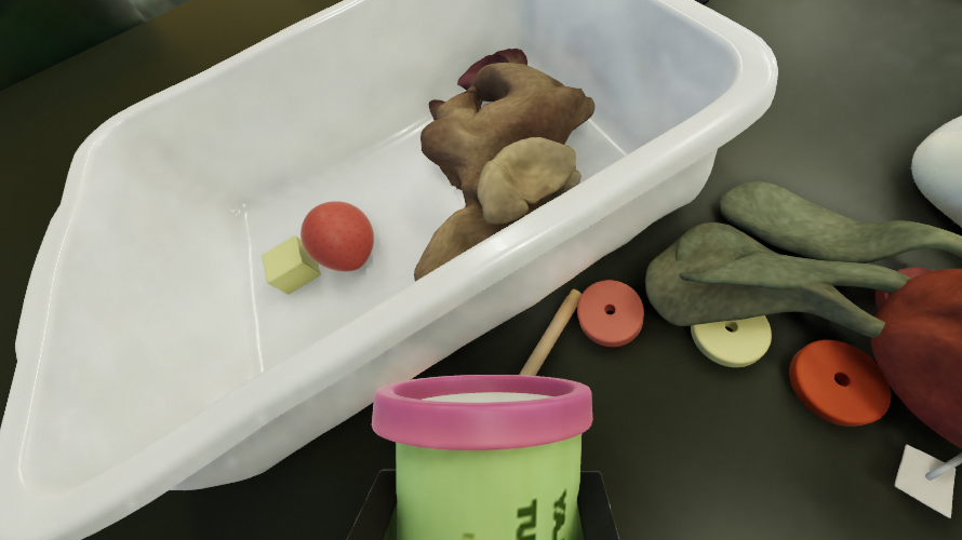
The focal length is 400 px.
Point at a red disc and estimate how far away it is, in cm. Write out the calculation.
Position in the image: (597, 300)
Edge pixels: (610, 279), (610, 346)
Size in the image = 346 - 279 = 67 px
Actual size ≈ 3.8 cm
Distance = focal length * actual size / size in the image = 400 * 3.8 / 67 = 22.7 cm
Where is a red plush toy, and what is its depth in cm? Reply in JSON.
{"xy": [952, 327], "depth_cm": 14.2}
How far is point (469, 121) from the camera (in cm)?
26.9
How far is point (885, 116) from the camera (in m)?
0.27
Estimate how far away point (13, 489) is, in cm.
14.1
